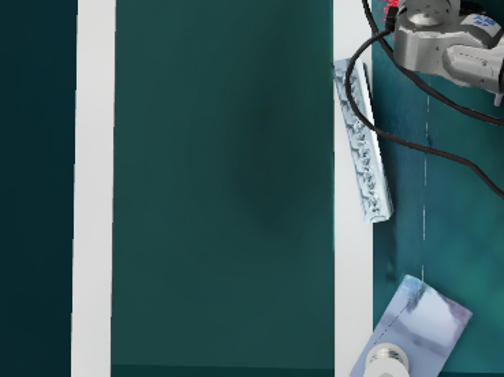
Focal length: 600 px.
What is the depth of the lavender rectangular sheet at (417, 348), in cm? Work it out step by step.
Real size ≈ 9.5 cm
Endpoints: (377, 325), (443, 363)
Apparent size = √((443 - 377)² + (363 - 325)²) = 76 px
Depth = focal length × real size / apparent size = 600 × 9.5 / 76 = 75.0 cm
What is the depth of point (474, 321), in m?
0.765
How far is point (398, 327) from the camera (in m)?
0.770
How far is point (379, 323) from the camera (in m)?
0.773
